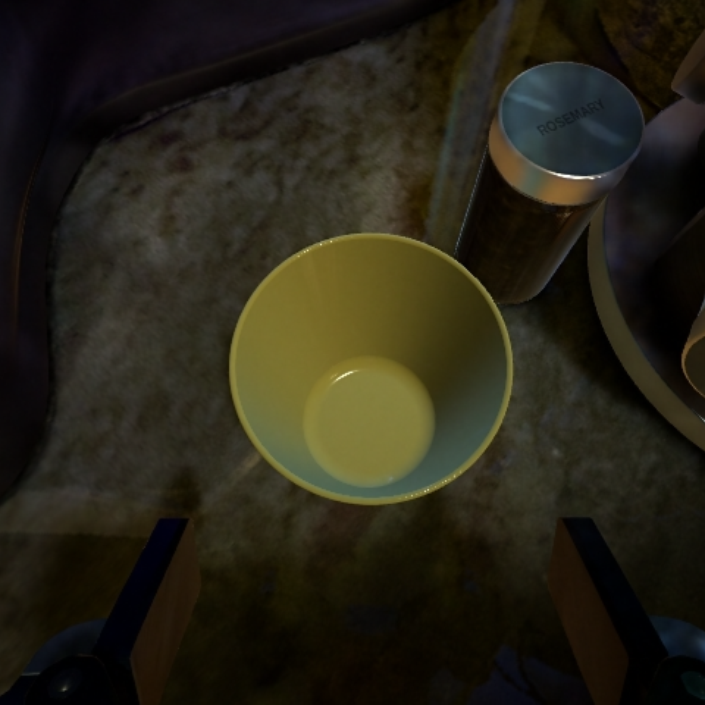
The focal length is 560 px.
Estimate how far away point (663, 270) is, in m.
0.216
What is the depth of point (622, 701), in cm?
9.8
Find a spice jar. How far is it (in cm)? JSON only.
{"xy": [522, 243], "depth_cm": 19.6}
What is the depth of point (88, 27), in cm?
27.7
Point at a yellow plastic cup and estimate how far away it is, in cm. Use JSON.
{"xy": [334, 367], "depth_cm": 23.1}
